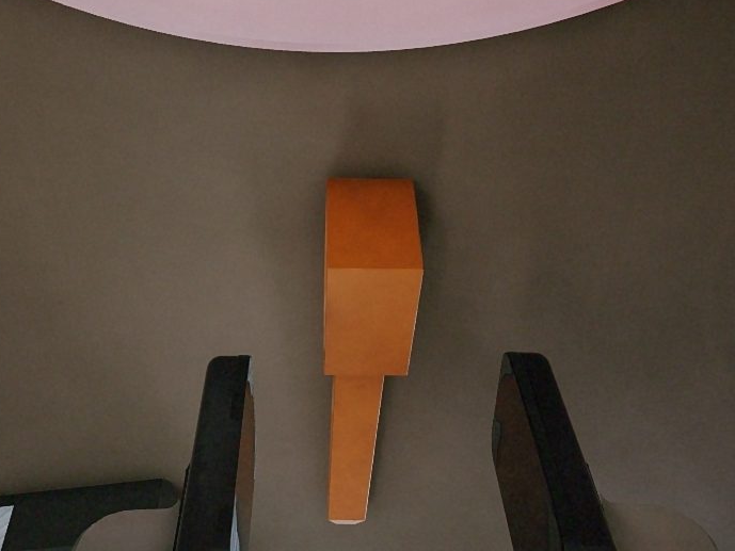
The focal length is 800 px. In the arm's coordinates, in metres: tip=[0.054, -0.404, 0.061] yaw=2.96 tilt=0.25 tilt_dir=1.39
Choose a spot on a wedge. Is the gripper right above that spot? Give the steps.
Wedge: at (376, 302)
Spot straight below the gripper: (363, 174)
Gap right in the image ≈ 0.002 m
Gap up in the image ≈ -0.010 m
Image right, in the arm's axes = (cos(yaw), sin(yaw)) = (cos(2.96), sin(2.96)) = (-0.984, 0.181)
Image up, in the arm's axes = (-sin(yaw), cos(yaw)) = (-0.181, -0.984)
Move = gap right × image right + gap up × image up = 0.002 × (-0.984, 0.181) + (-0.010) × (-0.181, -0.984) = (0.000, 0.010) m
New position = tip + move = (0.054, -0.404) + (0.000, 0.010) = (0.054, -0.394) m
Length of the move = √(0.000² + 0.010²) = 0.010 m
Lined up (within 0.02 m)? 0.010 < 0.02, so yes
